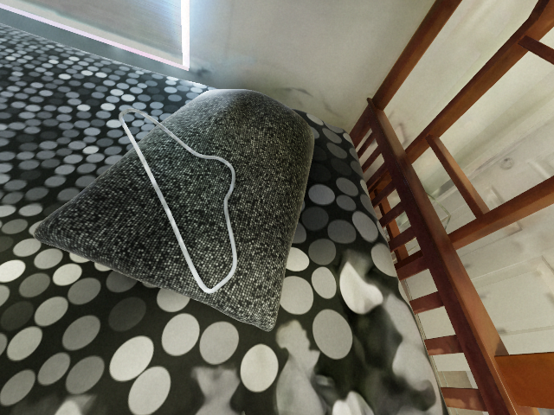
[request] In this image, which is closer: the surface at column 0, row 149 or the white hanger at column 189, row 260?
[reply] The white hanger at column 189, row 260 is in front.
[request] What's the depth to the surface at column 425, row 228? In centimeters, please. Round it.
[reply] About 59 centimeters from the camera.
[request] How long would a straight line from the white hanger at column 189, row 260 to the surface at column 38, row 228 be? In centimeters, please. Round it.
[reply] Roughly 28 centimeters.
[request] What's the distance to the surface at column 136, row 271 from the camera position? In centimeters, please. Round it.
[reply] I'd say 40 centimeters.
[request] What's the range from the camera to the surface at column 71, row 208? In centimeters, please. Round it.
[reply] Roughly 42 centimeters.
